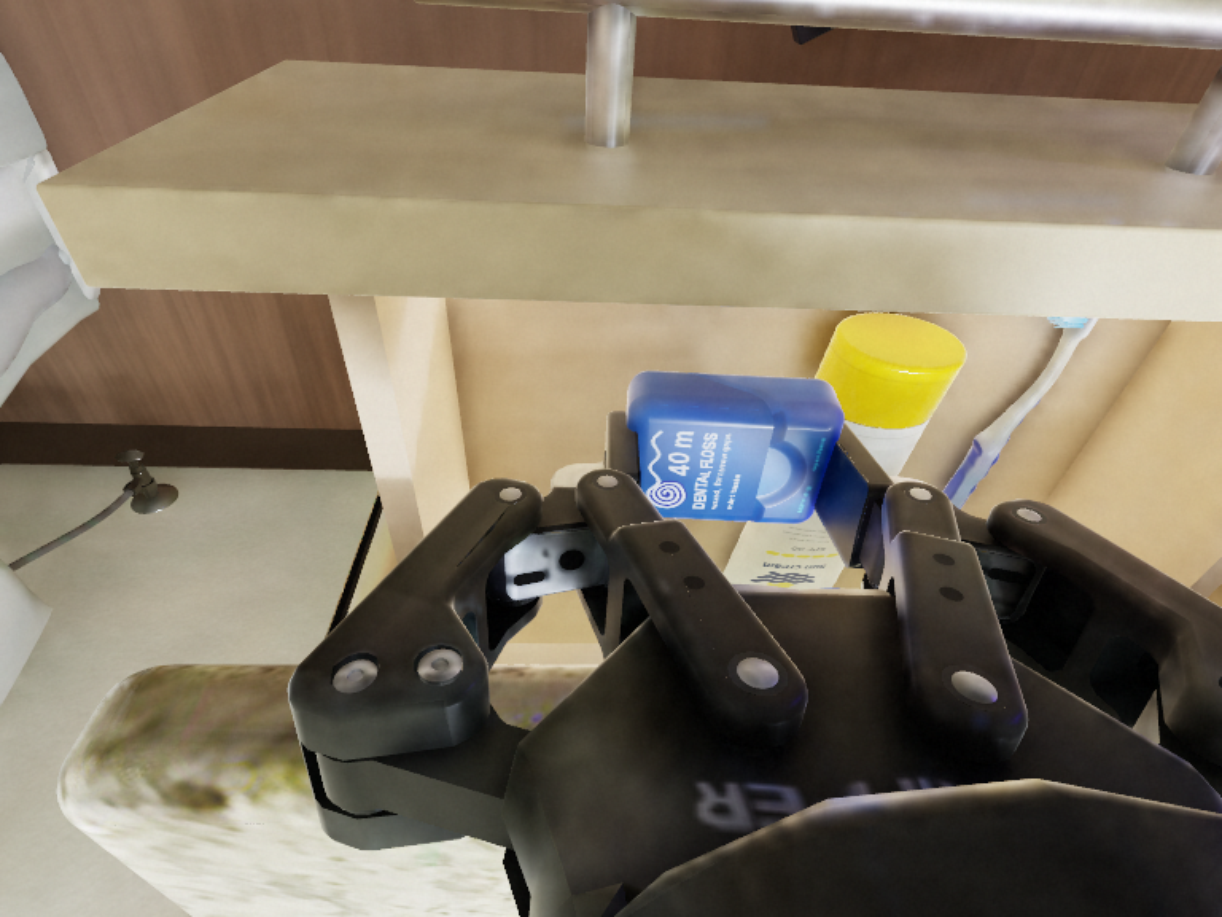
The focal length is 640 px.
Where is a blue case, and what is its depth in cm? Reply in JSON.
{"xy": [750, 448], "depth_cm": 15.2}
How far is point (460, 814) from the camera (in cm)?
7.7
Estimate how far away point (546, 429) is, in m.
0.25
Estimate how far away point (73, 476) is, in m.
1.00
